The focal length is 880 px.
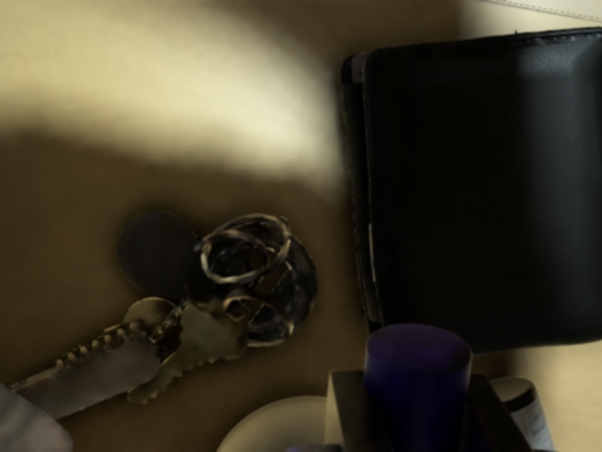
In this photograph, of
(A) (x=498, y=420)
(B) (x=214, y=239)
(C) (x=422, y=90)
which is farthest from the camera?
(B) (x=214, y=239)

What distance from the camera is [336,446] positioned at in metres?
0.142

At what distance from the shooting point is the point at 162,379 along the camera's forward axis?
324 millimetres

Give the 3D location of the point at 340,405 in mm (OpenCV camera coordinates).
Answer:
(7, 30, 150)

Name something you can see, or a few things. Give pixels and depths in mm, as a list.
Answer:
- keys (207, 267): 304 mm

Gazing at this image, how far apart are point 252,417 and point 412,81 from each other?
0.134 meters

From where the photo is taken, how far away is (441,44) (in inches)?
11.34

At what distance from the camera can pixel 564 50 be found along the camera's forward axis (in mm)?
290

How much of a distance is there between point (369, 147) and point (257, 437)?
0.341ft

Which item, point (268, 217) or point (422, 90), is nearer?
point (422, 90)

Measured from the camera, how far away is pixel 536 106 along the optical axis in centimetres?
29.2

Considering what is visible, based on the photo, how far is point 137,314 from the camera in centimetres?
32.2

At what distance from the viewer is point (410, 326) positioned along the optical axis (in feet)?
0.535

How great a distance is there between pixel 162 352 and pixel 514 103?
15.1 centimetres

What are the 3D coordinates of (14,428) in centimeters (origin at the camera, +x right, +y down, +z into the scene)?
(-8.6, 6.1, 26.3)

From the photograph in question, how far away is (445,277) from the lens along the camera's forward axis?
11.94 inches

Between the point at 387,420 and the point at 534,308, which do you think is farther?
the point at 534,308
